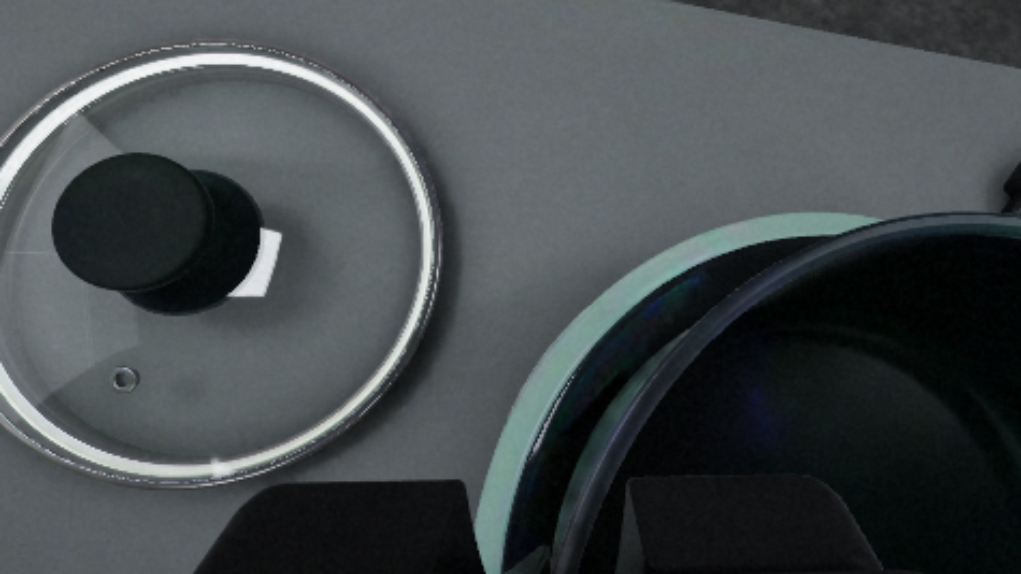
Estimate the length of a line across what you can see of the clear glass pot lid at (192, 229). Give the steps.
Actual size ≈ 19.6 cm
Endpoints: (192, 40), (192, 490)
Size in the image = 490 − 40 = 450 px
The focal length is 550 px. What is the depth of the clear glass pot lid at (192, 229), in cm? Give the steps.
Depth = focal length × actual size / size in the image = 550 × 19.6 / 450 = 24.0 cm
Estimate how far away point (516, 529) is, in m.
0.181
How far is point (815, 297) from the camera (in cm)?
18.7
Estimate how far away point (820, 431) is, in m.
0.196
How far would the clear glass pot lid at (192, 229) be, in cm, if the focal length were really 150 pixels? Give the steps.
Depth = focal length × actual size / size in the image = 150 × 19.6 / 450 = 6.5 cm
